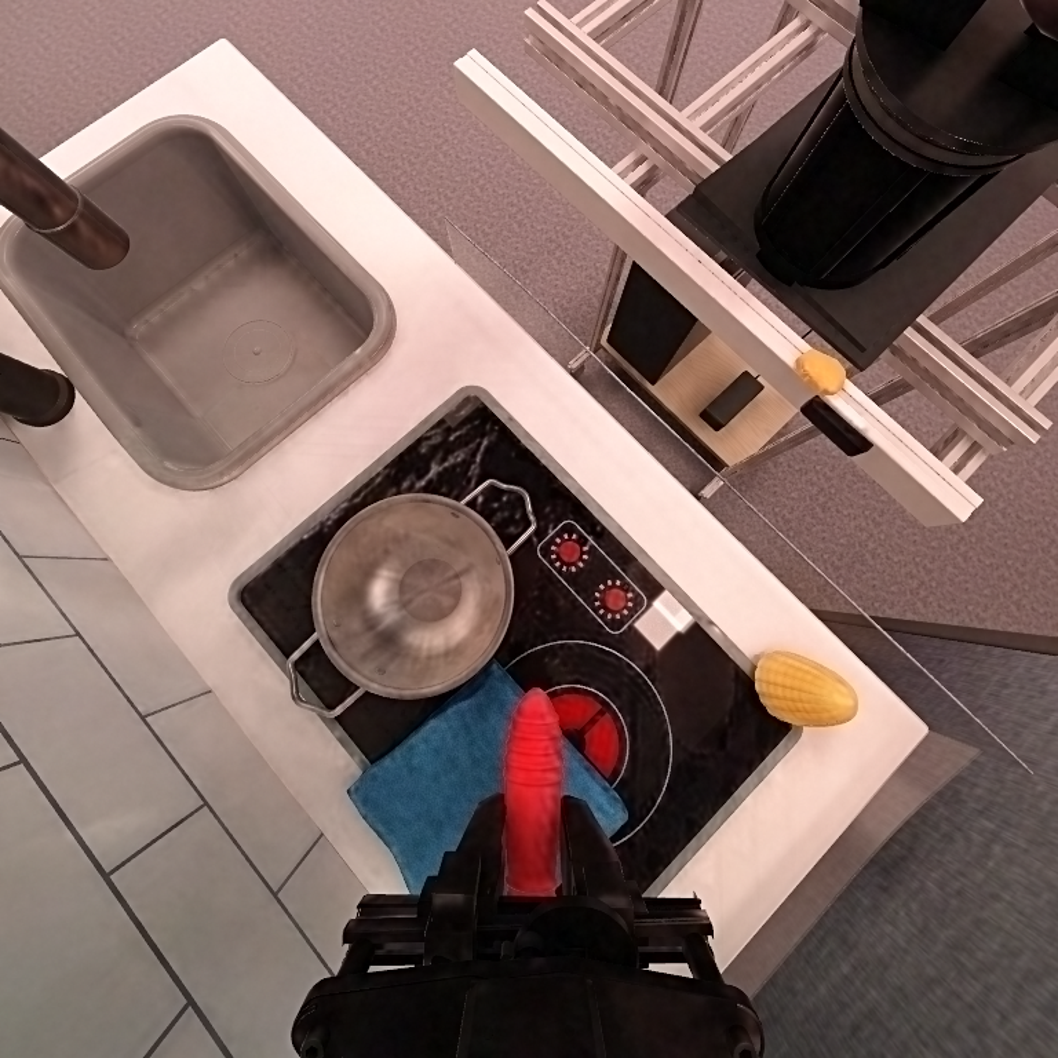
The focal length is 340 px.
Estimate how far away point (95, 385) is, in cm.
21.2
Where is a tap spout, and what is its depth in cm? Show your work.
Pixel: (39, 199)
Endpoints: (31, 231), (69, 183)
Size in pixels = sqrt((69 - 31)^2 + (231 - 183)^2) = 61 px
Real size ≈ 2.3 cm
Depth = focal length * real size / size in pixels = 340 * 2.3 / 61 = 12.8 cm
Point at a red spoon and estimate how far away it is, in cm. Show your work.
Pixel: (525, 828)
Endpoints: (504, 792), (561, 792)
Size in pixels = 561 - 504 = 57 px
Real size ≈ 2.2 cm
Depth = focal length * real size / size in pixels = 340 * 2.2 / 57 = 13.1 cm
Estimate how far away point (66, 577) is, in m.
0.175
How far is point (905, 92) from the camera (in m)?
0.140
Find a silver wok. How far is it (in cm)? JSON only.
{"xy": [422, 573], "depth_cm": 19.6}
